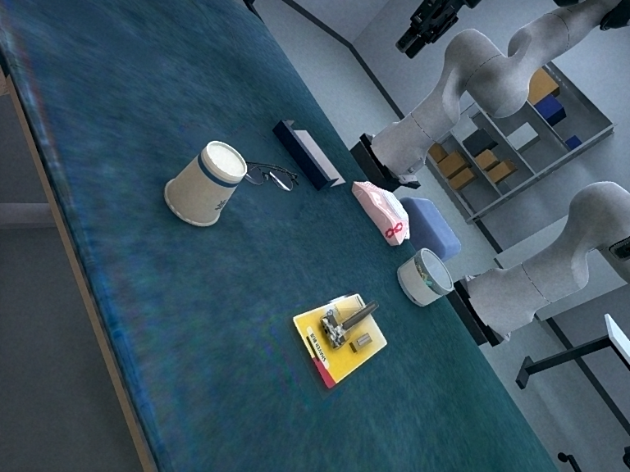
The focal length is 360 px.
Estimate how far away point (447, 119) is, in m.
0.95
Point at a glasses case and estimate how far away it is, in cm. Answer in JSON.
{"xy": [316, 156], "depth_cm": 78.0}
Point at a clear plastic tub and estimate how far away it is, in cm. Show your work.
Pixel: (425, 290)
Edge pixels: (403, 264), (429, 303)
Size in pixels = sqrt((429 - 403)^2 + (303 - 264)^2) = 47 px
Real size: about 8.9 cm
Distance from the camera = focal length * real size / size in pixels = 360 * 8.9 / 47 = 68.2 cm
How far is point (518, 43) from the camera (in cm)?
89.7
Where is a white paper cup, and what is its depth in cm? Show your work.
Pixel: (214, 178)
Edge pixels: (178, 216), (239, 154)
Size in pixels = sqrt((239 - 178)^2 + (216 - 154)^2) = 87 px
Real size: about 10.2 cm
Distance from the camera = focal length * real size / size in pixels = 360 * 10.2 / 87 = 42.2 cm
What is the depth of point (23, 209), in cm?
100.9
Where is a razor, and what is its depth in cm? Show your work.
Pixel: (329, 335)
Edge pixels: (326, 302), (359, 370)
Size in pixels = sqrt((359 - 326)^2 + (370 - 302)^2) = 76 px
Real size: about 9.9 cm
Distance from the camera = focal length * real size / size in pixels = 360 * 9.9 / 76 = 46.9 cm
